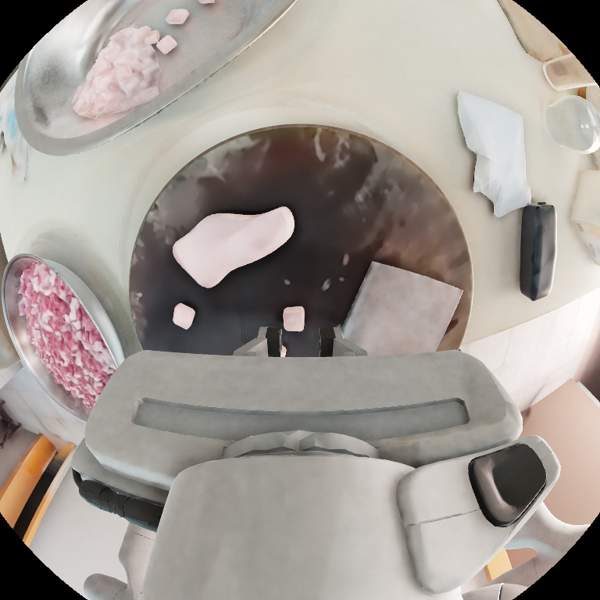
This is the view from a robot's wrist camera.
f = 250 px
Now find how far the crumpled white tissue at (497, 136) is from the pale pink cube at (294, 318). No need to be exact.
Approx. 10 in.
How far do you reckon the black case at (544, 261) is from the spot at (285, 88)? No need to be exact.
Approx. 12 in.
how far away is the black case at (544, 261) from the camera in this shot
No need to be exact.
Approx. 7 in.
At what distance from the camera does the spot at (147, 244) appear? No need to be exact.
Approx. 7 in.
How far is the spot at (449, 288) to the spot at (181, 458)? No need to be exact.
Approx. 8 in.
Checking: how far is the crumpled white tissue at (497, 136) from my camera right now? No need to be exact.
Approx. 6 in.
